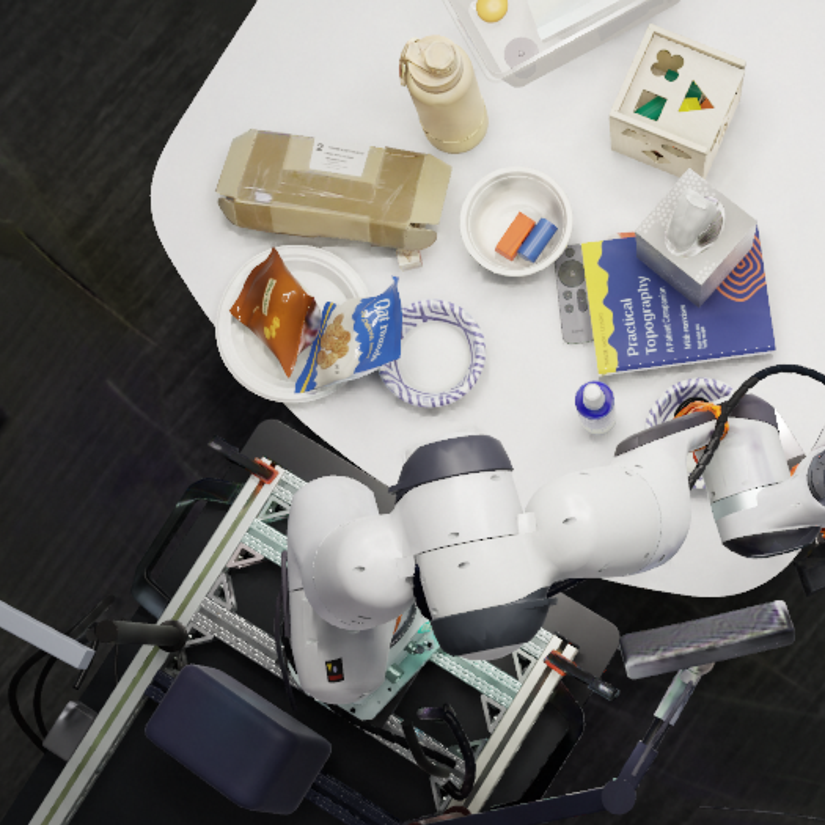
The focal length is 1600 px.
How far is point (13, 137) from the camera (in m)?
3.156
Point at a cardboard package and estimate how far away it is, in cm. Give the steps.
Location: (286, 197)
Edge pixels: (221, 174), (443, 205)
Size in pixels = √((443 − 221)² + (205 − 174)²) = 224 px
True size ≈ 31.6 cm
Depth = focal length × true size / size in pixels = 1600 × 31.6 / 224 = 225.7 cm
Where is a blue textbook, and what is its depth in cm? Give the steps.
Location: (624, 310)
Edge pixels: (589, 307), (766, 283)
Size in pixels = √((766 − 589)² + (307 − 283)²) = 179 px
True size ≈ 24.3 cm
Depth = focal length × true size / size in pixels = 1600 × 24.3 / 179 = 217.2 cm
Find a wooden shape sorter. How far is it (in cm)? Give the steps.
Location: (687, 54)
Edge pixels: (650, 166), (700, 42)
Size in pixels = √((700 − 650)² + (166 − 42)²) = 134 px
True size ≈ 19.1 cm
Depth = focal length × true size / size in pixels = 1600 × 19.1 / 134 = 228.1 cm
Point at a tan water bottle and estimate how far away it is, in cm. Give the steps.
Location: (465, 120)
Edge pixels: (418, 113), (480, 91)
Size in pixels = √((480 − 418)² + (113 − 91)²) = 66 px
True size ≈ 8.9 cm
Depth = focal length × true size / size in pixels = 1600 × 8.9 / 66 = 215.8 cm
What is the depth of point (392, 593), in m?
1.537
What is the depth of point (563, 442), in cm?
221.4
